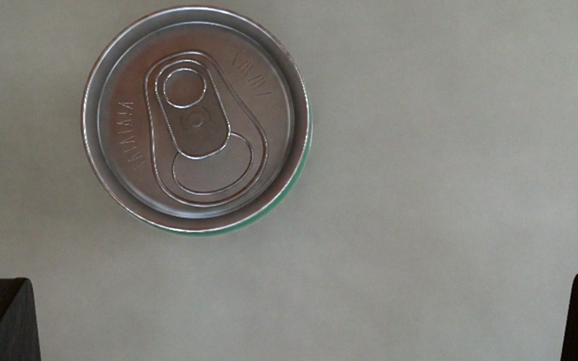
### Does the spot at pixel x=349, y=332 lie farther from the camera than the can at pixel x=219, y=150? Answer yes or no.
Yes

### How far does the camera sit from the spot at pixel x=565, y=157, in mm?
289 mm.

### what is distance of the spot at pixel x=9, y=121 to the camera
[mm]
It's roughly 280 mm from the lens.

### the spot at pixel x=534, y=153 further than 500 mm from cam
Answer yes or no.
No

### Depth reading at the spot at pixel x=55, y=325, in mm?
The depth is 279 mm.

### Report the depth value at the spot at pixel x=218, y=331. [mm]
Somewhere near 281 mm.

